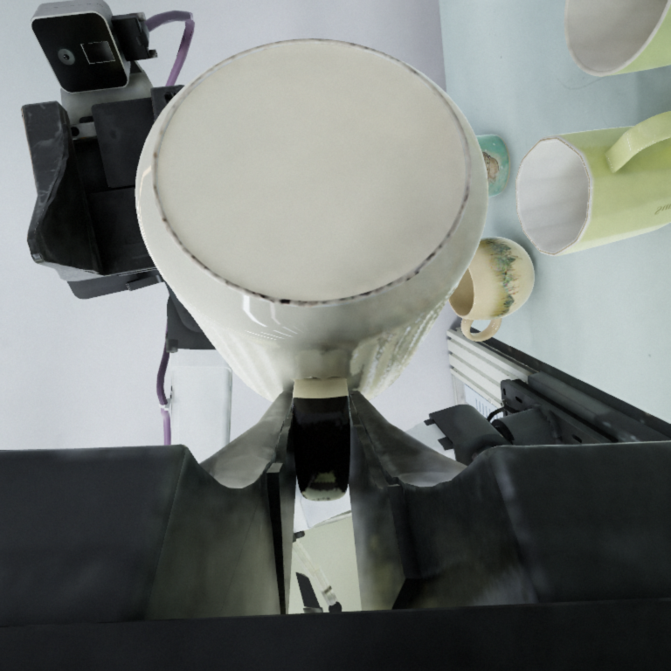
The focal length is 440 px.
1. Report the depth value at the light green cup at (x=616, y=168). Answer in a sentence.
The light green cup at (x=616, y=168) sits about 277 mm away.
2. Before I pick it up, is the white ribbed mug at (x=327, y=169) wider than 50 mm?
yes
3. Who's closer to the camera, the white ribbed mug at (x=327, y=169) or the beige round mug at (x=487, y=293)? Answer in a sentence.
The white ribbed mug is in front.
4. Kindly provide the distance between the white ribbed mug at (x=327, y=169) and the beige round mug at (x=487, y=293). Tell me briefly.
Estimated: 447 mm.
